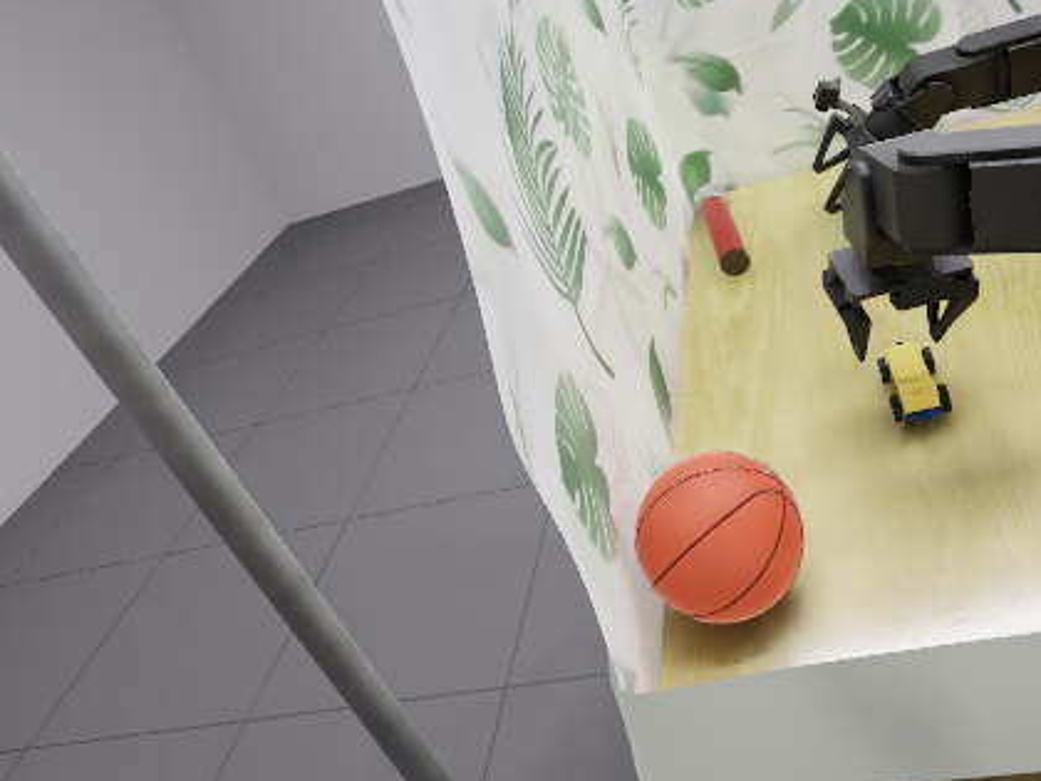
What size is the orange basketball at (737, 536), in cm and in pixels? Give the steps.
Physical span ≈ 12.8 cm
Edge pixels: (634, 536), (805, 536)
Span in the image = 805 − 634 = 171 px
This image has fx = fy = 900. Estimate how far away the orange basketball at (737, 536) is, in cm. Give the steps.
Depth = focal length × physical span ÷ span in the image = 900 × 12.8 ÷ 171 = 67.4 cm
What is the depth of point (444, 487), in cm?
236.3
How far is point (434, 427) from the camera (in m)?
2.636
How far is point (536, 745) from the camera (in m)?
1.597
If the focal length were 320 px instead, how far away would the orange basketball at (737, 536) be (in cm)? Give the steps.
Depth = focal length × physical span ÷ span in the image = 320 × 12.8 ÷ 171 = 24.0 cm
